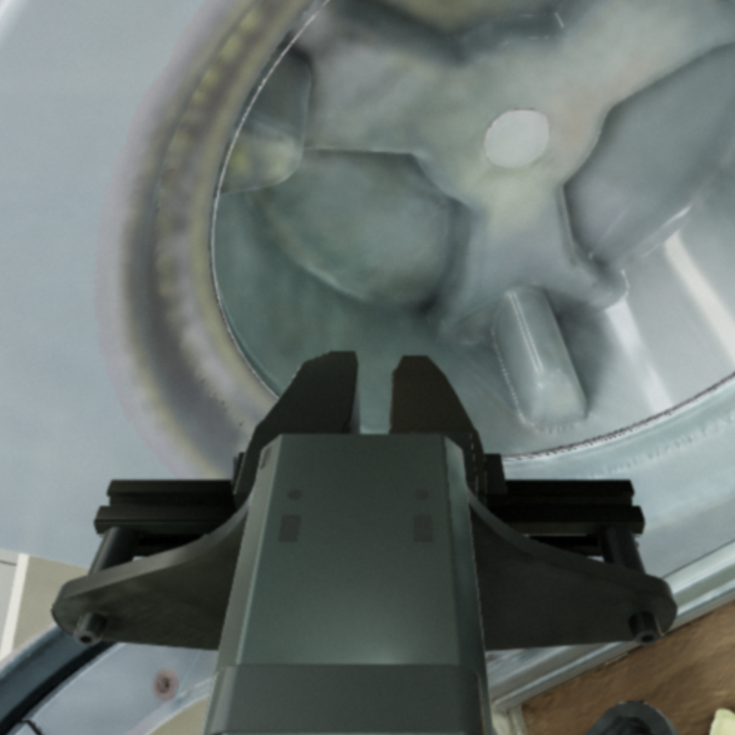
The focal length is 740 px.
Question: Along the viewing direction, how far away is pixel (435, 377) (millimetres)? Format: JSON
Answer: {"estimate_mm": 160}

Question: Along the viewing direction, how far away is pixel (255, 576) (millimetres)? Format: JSON
Answer: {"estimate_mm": 86}

Question: Along the viewing direction, how far away is pixel (476, 707) (millimetres)? Format: JSON
Answer: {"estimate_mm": 73}

Question: Along the viewing direction, how far away is pixel (567, 448) (millimetres)? Format: JSON
Answer: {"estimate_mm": 321}

Question: Along the viewing direction, how far away is pixel (701, 703) (millimetres)? Format: JSON
Answer: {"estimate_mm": 358}

Question: Along the viewing direction, how far away is pixel (537, 243) (millimetres)? Format: JSON
Answer: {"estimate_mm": 324}

Question: How far away does pixel (400, 76) sit from the point where this was shot (millimetres)? Format: JSON
Answer: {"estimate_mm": 256}

Question: What is the true 3D distance from pixel (701, 703) to pixel (537, 243) (millimetres)? Format: JSON
Answer: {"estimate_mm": 235}

